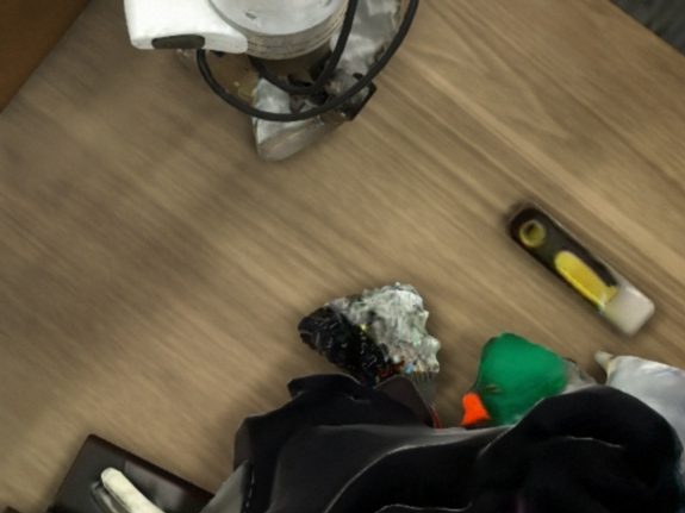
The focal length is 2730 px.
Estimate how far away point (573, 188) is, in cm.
172.8
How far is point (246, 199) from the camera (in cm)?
173.6
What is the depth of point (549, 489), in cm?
152.8
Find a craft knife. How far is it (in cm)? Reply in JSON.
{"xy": [572, 260], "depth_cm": 169.8}
